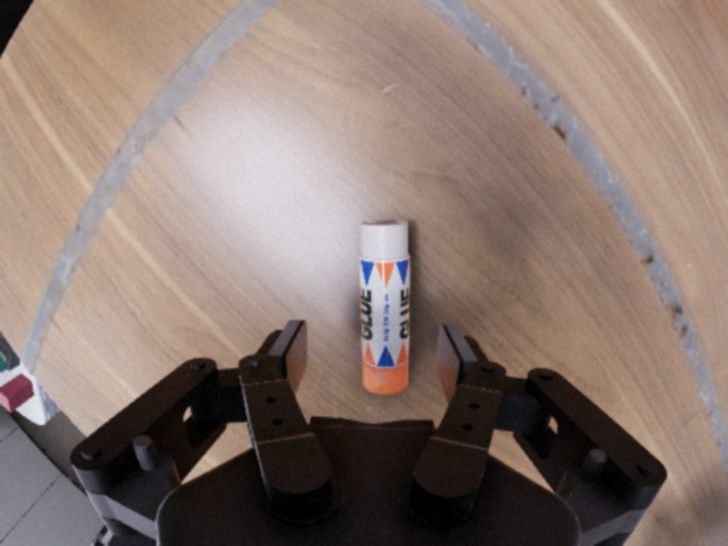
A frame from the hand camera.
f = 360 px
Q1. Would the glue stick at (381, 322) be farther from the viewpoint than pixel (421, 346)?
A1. No.

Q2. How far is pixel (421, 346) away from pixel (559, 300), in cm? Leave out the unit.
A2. 9.4

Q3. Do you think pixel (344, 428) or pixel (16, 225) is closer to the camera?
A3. pixel (344, 428)

